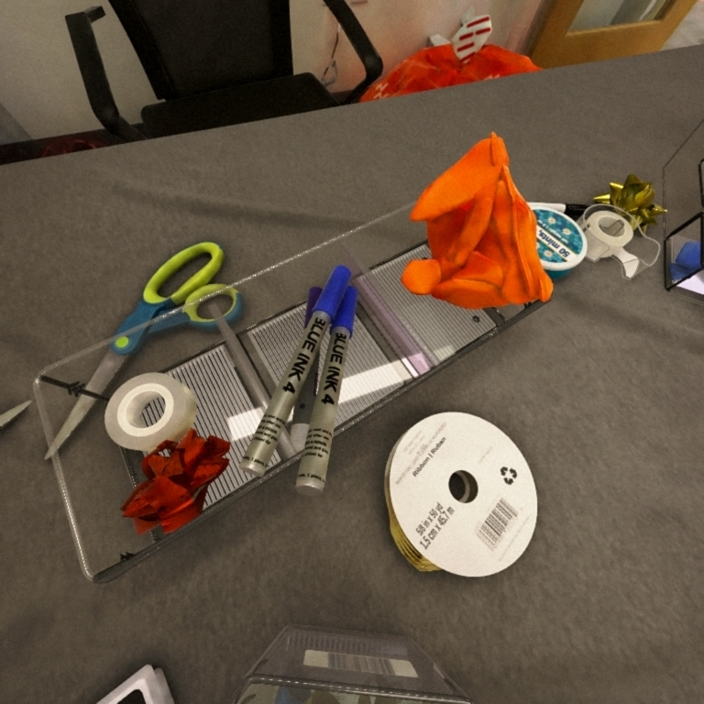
the spot at pixel <501, 608> observed depth = 0.198m
Distance (the spot at pixel <501, 608>, the red bow decoration at pixel <185, 491>) = 0.212m
the white ribbon spool at pixel <436, 448> / the marker at pixel <264, 439> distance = 0.118m
which nearer the marker at pixel <264, 439> or the white tape roll at pixel <124, 412> = the marker
3D dist the white tape roll at pixel <124, 412> to the clear bin at pixel <306, 647> = 0.180m
